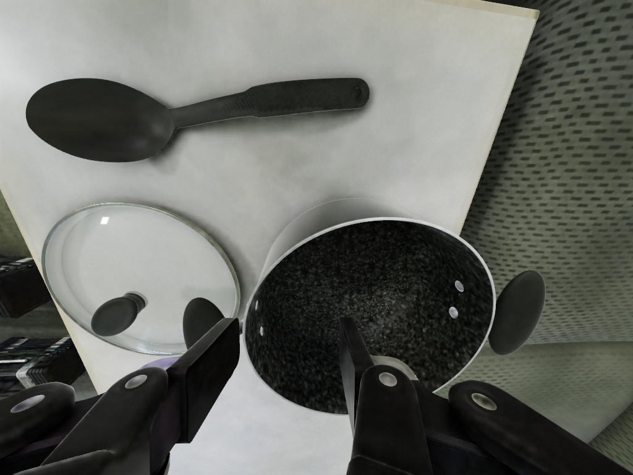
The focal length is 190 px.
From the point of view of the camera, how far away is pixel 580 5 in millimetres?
210

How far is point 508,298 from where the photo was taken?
17.8cm

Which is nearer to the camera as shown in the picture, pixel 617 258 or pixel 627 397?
pixel 617 258

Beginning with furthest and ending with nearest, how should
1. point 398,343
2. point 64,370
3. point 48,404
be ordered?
point 64,370
point 398,343
point 48,404

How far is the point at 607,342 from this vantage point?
433 mm

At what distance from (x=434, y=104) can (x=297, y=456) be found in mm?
709

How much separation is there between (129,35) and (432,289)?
0.420m

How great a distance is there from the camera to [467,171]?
0.773 feet

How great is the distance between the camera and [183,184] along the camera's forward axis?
0.729ft

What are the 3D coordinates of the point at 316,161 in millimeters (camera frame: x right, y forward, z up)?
(0, 222, 89)

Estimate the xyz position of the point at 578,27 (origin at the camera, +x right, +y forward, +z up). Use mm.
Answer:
(293, 214, 234)

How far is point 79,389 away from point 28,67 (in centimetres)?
146.8

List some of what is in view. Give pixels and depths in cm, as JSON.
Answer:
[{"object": "black spoon", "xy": [57, 114], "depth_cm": 16.6}, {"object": "clear glass pot lid", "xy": [146, 268], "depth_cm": 22.0}]

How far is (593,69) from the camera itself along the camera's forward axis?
0.218m

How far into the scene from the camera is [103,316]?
0.665 ft

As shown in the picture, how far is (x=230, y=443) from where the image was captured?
1.334 ft

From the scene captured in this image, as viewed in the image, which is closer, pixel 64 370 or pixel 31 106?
pixel 31 106

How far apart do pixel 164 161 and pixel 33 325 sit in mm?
1240
